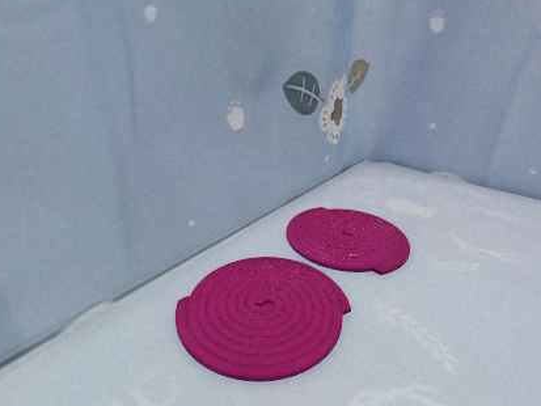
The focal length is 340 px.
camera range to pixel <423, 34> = 18.8 inches
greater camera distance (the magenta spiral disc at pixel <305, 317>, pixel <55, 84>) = The magenta spiral disc at pixel <305, 317>
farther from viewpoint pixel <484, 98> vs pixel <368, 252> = Pixel <484, 98>
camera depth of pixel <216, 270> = 11.7 inches
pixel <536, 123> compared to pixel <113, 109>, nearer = Pixel <113, 109>
